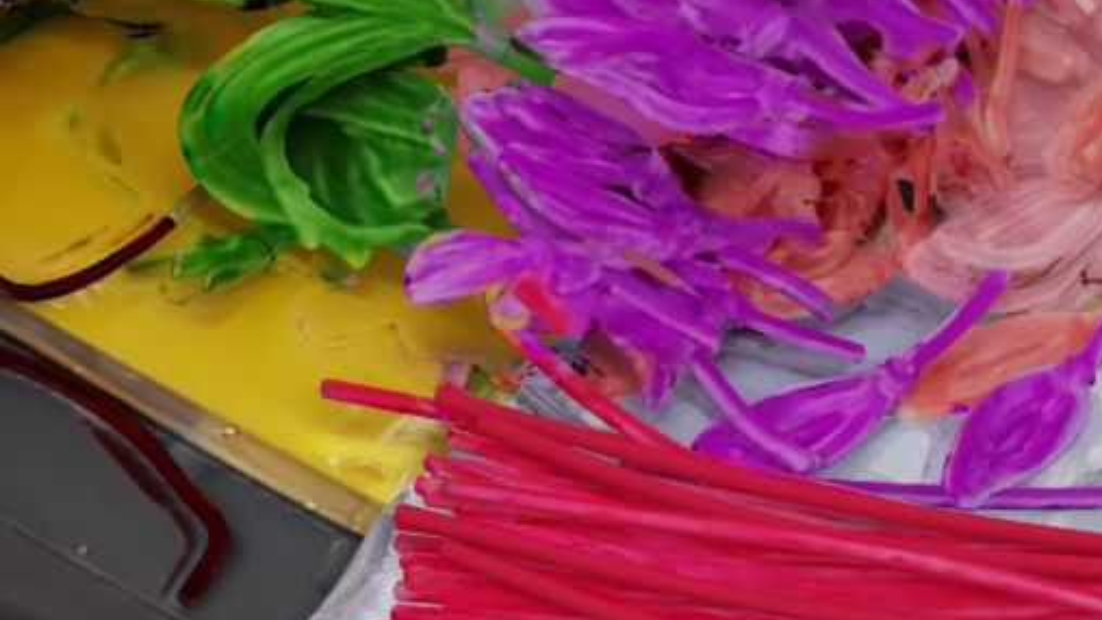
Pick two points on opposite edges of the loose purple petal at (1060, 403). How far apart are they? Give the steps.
Physical size ≈ 2.9 cm
Edges: (1033, 368), (1082, 432)
Size in pixels = √((1082 − 1033)² + (432 − 368)²) = 81 px
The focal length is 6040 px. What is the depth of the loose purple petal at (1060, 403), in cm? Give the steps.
Depth = focal length × physical size / size in pixels = 6040 × 2.9 / 81 = 216.2 cm
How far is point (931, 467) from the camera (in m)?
2.04
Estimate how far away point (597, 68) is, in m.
2.00
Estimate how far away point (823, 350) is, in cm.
204.5
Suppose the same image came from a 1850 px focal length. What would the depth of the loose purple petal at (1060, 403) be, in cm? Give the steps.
Depth = focal length × physical size / size in pixels = 1850 × 2.9 / 81 = 66.2 cm
